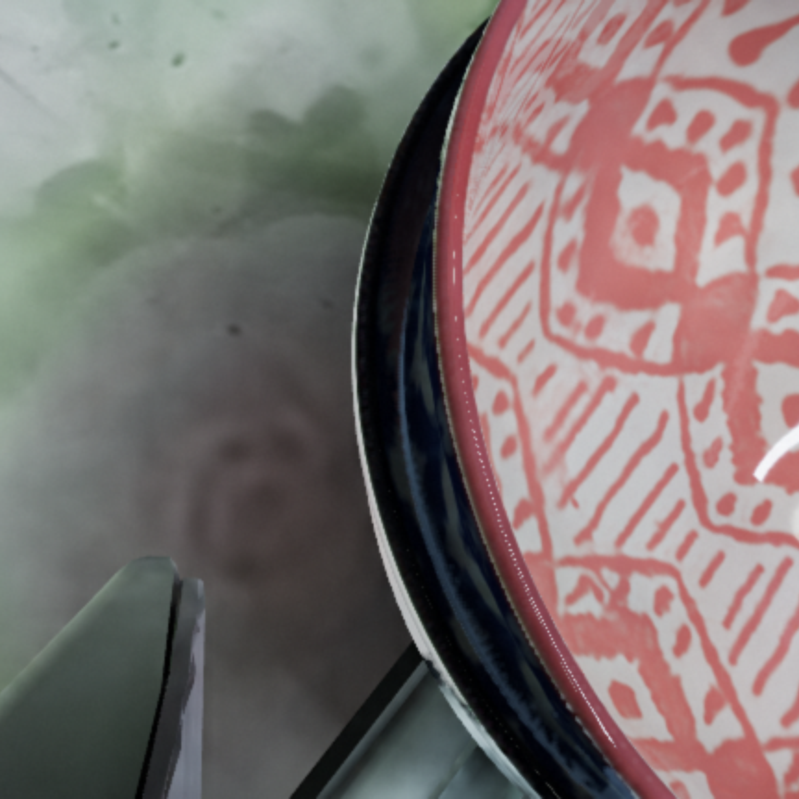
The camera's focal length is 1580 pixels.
I'd like the distance from the camera to pixel (563, 276). Answer in cm. Answer: 18.3
Robot self-check: advance 2 centimetres in gripper direction; still short of pixel (452, 515)? Answer yes or no. Answer: Yes
Is pixel (563, 276) positioned to the left or right of the gripper in this frame? Answer: right
